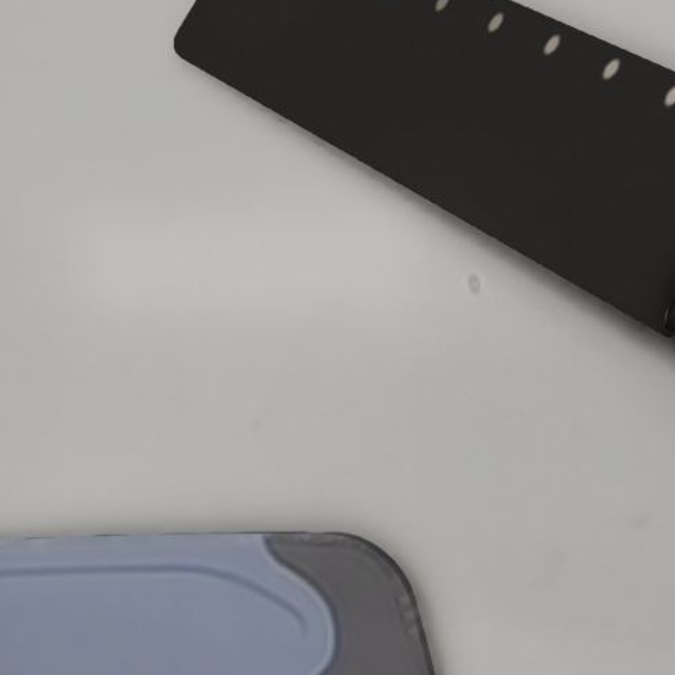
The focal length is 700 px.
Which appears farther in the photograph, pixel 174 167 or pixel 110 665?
pixel 174 167

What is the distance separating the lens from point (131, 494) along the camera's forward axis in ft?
0.708

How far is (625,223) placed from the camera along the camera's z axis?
17.0 centimetres

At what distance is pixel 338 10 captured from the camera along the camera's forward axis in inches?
8.48

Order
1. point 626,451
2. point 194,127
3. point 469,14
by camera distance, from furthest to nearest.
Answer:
1. point 194,127
2. point 469,14
3. point 626,451

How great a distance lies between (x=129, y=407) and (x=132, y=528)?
1.46 inches

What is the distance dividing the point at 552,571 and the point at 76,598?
0.461ft

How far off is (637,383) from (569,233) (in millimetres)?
41

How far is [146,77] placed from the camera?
0.241 m

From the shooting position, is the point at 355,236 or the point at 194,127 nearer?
the point at 355,236

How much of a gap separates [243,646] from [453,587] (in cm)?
6.1

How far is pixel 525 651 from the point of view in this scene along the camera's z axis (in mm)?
165

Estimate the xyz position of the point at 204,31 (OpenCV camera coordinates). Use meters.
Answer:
(-0.039, -0.091, 0.233)

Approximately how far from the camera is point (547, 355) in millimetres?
178

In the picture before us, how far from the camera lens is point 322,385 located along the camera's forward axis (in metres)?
0.199

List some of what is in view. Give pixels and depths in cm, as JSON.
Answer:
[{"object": "black cleaver knife", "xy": [355, 28], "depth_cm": 21.2}]

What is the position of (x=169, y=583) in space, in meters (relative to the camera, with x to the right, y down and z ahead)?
(-0.048, 0.072, 0.199)

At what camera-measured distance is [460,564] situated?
175 mm
